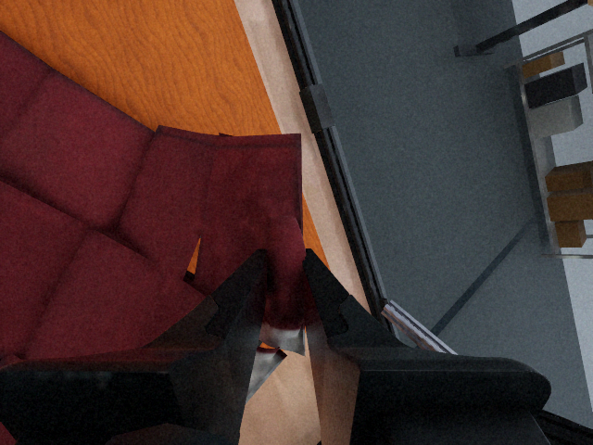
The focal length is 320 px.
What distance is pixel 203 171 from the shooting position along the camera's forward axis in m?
0.186

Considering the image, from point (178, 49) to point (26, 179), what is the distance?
154 millimetres

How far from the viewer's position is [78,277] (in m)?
0.195

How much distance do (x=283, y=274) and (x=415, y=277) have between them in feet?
6.216

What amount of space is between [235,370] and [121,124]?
0.205m

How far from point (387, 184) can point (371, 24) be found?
88.1 cm

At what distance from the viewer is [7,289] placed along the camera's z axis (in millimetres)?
184

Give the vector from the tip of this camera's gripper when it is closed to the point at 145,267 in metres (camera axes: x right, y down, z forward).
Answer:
(-0.085, 0.012, 0.066)

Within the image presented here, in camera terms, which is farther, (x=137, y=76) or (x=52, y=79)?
(x=137, y=76)

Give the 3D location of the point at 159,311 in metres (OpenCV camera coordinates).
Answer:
(-0.074, 0.048, 0.171)

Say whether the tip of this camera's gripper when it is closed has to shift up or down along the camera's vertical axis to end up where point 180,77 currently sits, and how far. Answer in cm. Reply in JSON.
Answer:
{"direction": "up", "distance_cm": 13.6}

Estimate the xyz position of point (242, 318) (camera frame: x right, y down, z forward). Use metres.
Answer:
(-0.014, 0.025, 0.082)

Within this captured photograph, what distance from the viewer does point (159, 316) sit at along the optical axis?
0.170m

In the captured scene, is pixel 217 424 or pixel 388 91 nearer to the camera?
pixel 217 424

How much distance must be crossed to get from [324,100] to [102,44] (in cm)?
27.9

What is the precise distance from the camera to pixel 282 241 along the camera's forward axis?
0.107 meters

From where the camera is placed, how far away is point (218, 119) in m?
0.285

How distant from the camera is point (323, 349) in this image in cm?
7.4

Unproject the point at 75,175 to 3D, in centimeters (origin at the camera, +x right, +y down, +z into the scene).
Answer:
(-14.5, -3.1, 20.8)

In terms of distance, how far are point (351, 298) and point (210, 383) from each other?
3.9cm

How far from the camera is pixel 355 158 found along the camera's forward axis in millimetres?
1597

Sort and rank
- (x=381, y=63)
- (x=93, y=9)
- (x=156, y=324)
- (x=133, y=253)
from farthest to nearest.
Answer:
(x=381, y=63), (x=93, y=9), (x=133, y=253), (x=156, y=324)

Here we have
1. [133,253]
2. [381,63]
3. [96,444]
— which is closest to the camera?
[96,444]

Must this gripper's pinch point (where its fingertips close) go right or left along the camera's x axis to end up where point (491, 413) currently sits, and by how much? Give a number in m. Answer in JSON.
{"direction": "right", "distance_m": 0.034}

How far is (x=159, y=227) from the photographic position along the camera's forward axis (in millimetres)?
194

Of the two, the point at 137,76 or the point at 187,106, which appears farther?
the point at 187,106

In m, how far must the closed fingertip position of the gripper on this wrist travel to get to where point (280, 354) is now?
0.038
